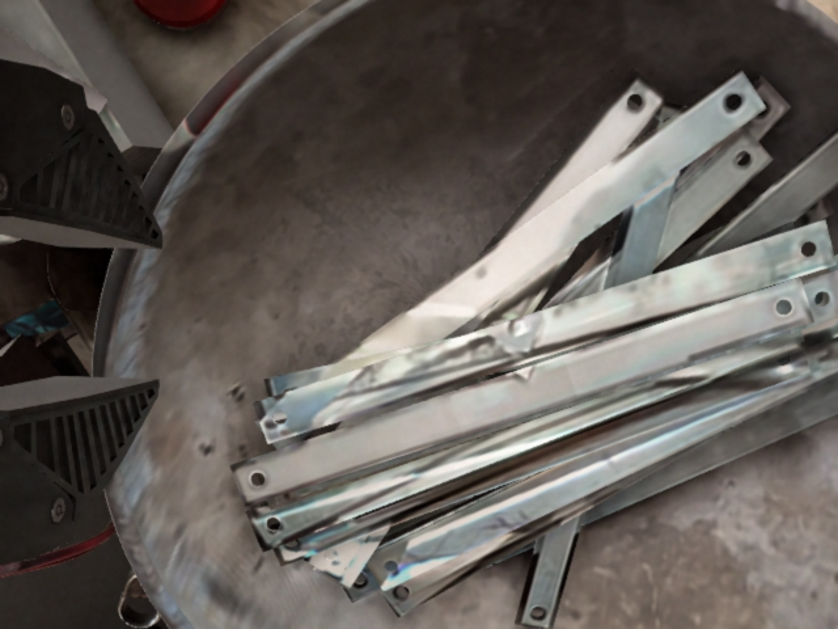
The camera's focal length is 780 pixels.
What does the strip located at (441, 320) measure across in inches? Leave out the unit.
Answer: 0.7
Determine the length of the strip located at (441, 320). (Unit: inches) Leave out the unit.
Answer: 6.9
